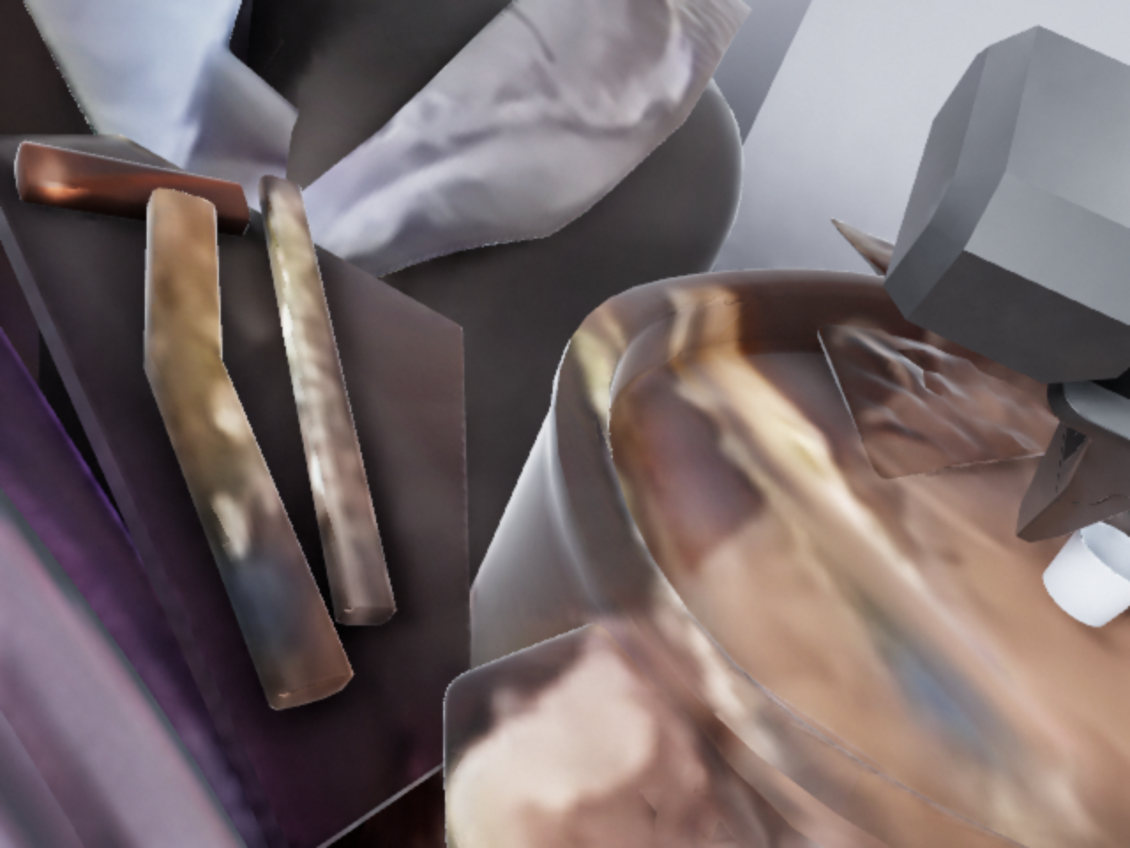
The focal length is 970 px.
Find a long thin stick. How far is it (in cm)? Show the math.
Position in the image: (339, 472)
Endpoints: (296, 404), (347, 395)
Size in the image = √((347 − 296)² + (404 − 395)²) = 52 px
Physical size ≈ 1.4 cm
Distance = focal length × physical size / size in the image = 970 × 1.4 / 52 = 26.1 cm
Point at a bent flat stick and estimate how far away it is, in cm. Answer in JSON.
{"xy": [205, 421], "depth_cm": 23.2}
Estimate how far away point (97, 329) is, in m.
0.251
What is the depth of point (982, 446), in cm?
28.5
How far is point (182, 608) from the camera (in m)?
0.212
